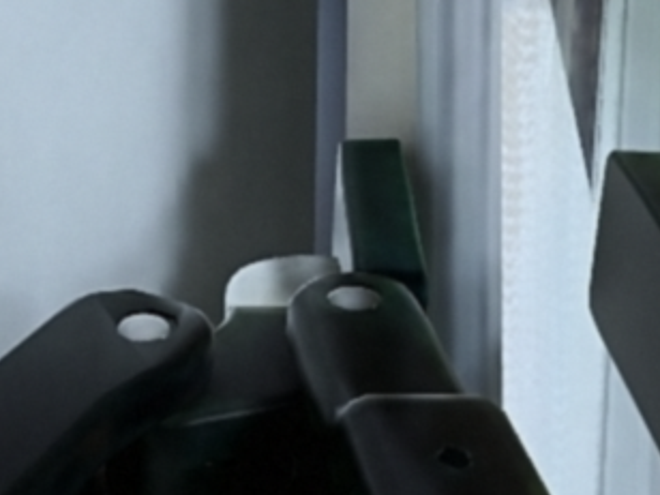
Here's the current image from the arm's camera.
point (463, 56) depth estimate: 6.3 inches
point (283, 198) camera range: 8.7 inches
sensor-to-point (279, 253) distance: 8.7 inches
point (144, 431) distance from viewpoint: 4.5 inches
measured distance point (386, 78) to point (463, 56): 0.5 inches
sensor-to-point (54, 354) distance: 4.5 inches
range point (144, 431) to point (279, 253): 4.2 inches
point (457, 142) depth (from camera): 6.3 inches
